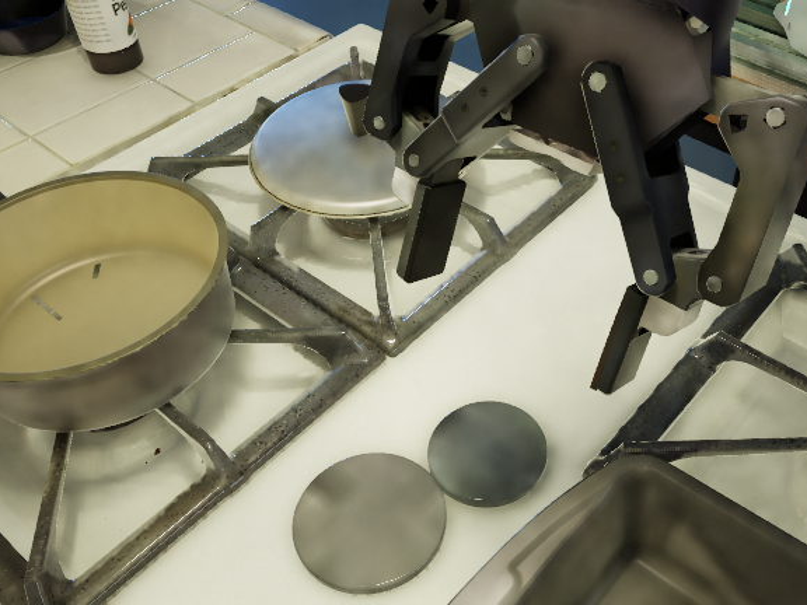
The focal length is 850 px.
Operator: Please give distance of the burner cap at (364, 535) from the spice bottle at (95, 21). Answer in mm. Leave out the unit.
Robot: 510
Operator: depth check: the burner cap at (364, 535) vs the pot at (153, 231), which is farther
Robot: pot
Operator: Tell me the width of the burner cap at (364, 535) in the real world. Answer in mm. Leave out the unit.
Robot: 78
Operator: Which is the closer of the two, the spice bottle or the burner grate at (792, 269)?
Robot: burner grate
